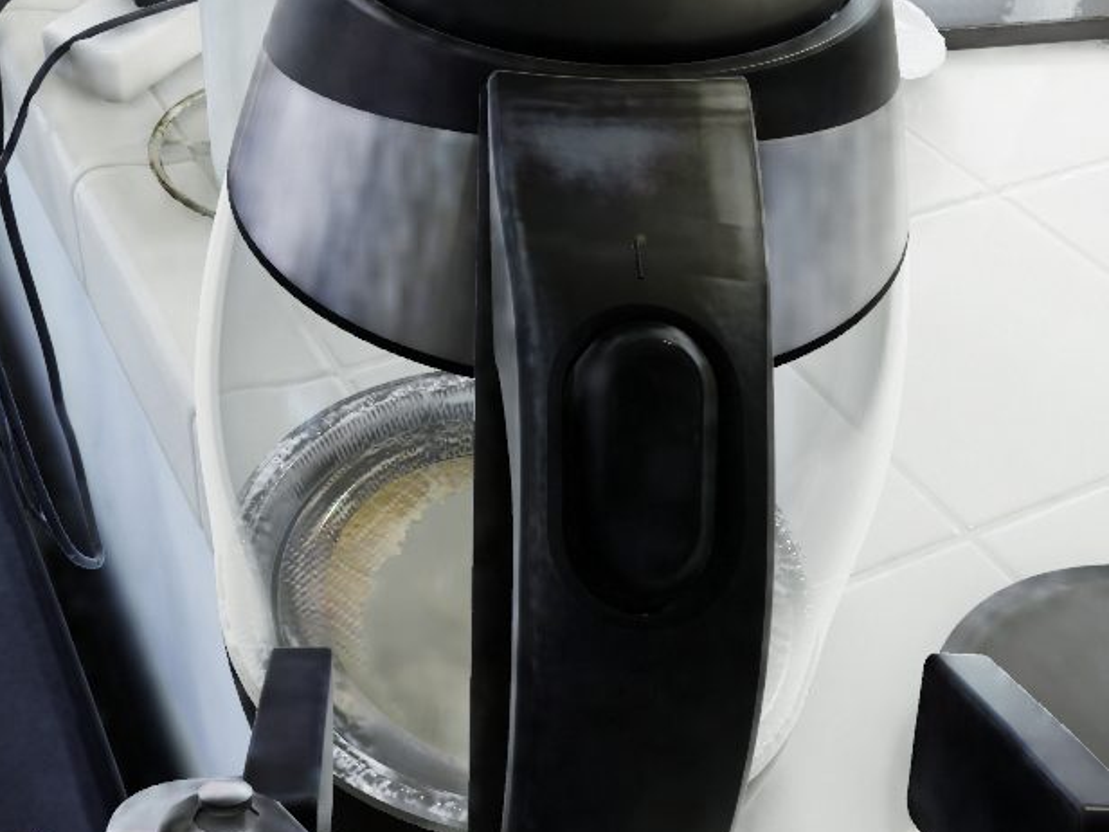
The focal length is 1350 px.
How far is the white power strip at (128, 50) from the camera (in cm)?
59.3
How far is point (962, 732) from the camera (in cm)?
14.9
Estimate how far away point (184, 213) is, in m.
0.549
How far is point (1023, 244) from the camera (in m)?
0.556
